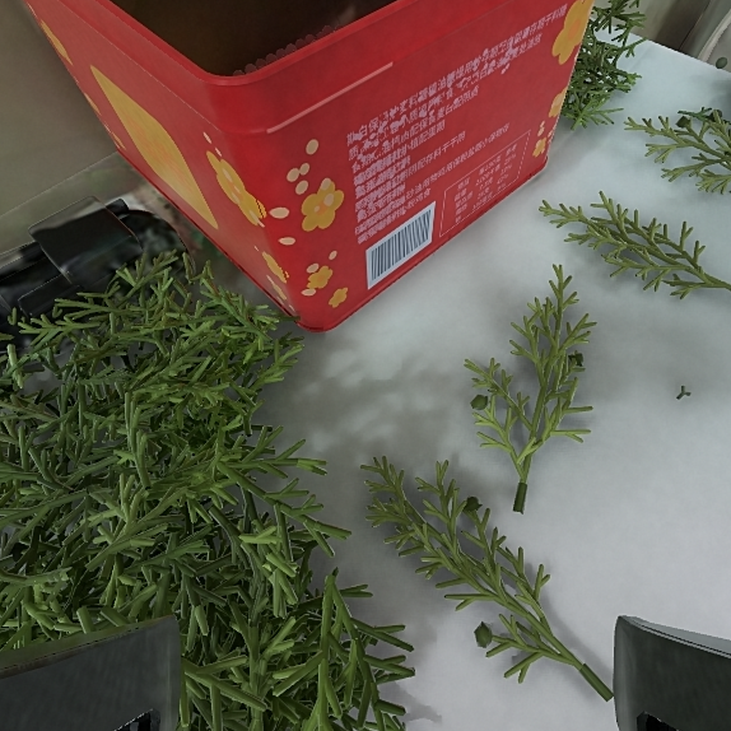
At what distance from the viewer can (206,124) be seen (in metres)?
0.15

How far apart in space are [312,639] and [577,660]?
86mm

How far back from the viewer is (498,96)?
21.1 centimetres

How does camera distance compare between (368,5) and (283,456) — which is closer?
(283,456)

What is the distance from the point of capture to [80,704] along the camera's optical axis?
4.7cm

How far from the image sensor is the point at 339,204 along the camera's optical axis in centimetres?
18.3

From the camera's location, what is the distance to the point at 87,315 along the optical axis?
226 mm

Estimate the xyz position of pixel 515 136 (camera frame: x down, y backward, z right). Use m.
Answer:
(-0.108, -0.242, 0.071)

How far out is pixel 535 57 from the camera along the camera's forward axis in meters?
0.21

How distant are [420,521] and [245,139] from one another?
13.5 centimetres

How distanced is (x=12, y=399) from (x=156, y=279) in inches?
2.99

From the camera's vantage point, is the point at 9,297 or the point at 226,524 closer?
the point at 226,524

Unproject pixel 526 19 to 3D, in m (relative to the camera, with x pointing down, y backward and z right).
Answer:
(-0.129, -0.192, 0.060)

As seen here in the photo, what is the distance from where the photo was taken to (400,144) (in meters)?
0.19

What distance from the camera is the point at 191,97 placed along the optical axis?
14.7 centimetres

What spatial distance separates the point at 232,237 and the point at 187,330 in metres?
0.04

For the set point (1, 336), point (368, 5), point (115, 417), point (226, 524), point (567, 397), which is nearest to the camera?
point (226, 524)

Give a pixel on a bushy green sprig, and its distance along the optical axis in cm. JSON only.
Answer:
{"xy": [10, 445], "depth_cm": 17.7}
